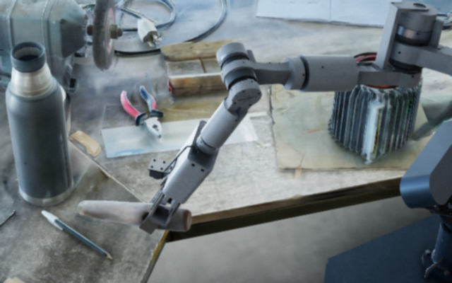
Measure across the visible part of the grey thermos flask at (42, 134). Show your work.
True size: about 9.5 cm
Opposite edges: (11, 138), (67, 131)
Size in pixels = sqrt((67 - 11)^2 + (138 - 131)^2) = 56 px
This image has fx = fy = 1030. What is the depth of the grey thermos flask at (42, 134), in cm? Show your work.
Distance = focal length * true size / size in pixels = 1030 * 9.5 / 56 = 174.7 cm
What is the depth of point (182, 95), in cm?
209.4
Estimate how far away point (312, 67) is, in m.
1.552
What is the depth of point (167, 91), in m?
2.104
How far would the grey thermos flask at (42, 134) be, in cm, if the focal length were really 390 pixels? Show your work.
Distance = focal length * true size / size in pixels = 390 * 9.5 / 56 = 66.2 cm
